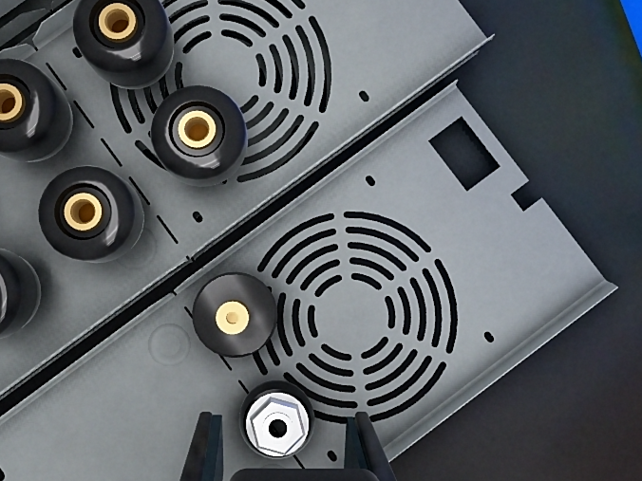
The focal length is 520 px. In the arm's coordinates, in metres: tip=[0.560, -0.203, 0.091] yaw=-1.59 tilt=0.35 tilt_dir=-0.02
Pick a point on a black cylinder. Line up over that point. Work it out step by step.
Black cylinder: at (133, 22)
Spot straight below the gripper: (279, 409)
Error right in the picture ≈ -0.049 m
Error up in the picture ≈ 0.136 m
Picture right, in the arm's axes = (cos(yaw), sin(yaw)) = (cos(-1.59), sin(-1.59)) = (-0.019, -1.000)
Picture up, in the arm's axes = (-sin(yaw), cos(yaw)) = (1.000, -0.019)
Move = error right × picture right + error up × picture up = -0.049 × (-0.019, -1.000) + 0.136 × (1.000, -0.019) = (0.137, 0.046) m
Goal = tip + move = (0.560, -0.203) + (0.137, 0.046) = (0.697, -0.157) m
Length of the move = √(0.137² + 0.046²) = 0.145 m
Lined up before moving (within 0.02 m)? 0.145 ≥ 0.02, so no
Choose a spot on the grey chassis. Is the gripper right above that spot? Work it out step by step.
Grey chassis: at (517, 284)
Spot straight below the gripper: (279, 409)
Error right in the picture ≈ 0.097 m
Error up in the picture ≈ 0.051 m
Picture right, in the arm's axes = (cos(yaw), sin(yaw)) = (cos(-1.59), sin(-1.59)) = (-0.019, -1.000)
Picture up, in the arm's axes = (-sin(yaw), cos(yaw)) = (1.000, -0.019)
Move = error right × picture right + error up × picture up = 0.097 × (-0.019, -1.000) + 0.051 × (1.000, -0.019) = (0.049, -0.098) m
Goal = tip + move = (0.560, -0.203) + (0.049, -0.098) = (0.609, -0.301) m
Length of the move = √(0.049² + (-0.098)²) = 0.110 m
Lined up (within 0.02 m)? 0.110 ≥ 0.02, so no
